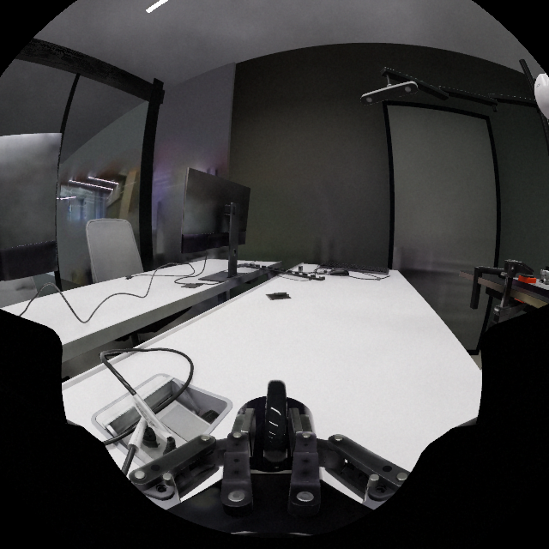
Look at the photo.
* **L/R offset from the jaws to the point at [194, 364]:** Left by 0.15 meters
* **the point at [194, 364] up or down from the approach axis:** Down
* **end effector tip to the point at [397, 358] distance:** 0.35 meters
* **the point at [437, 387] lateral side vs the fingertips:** Right
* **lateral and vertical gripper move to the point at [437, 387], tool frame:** Right by 0.27 meters / down by 0.06 meters
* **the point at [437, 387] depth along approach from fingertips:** 0.14 meters
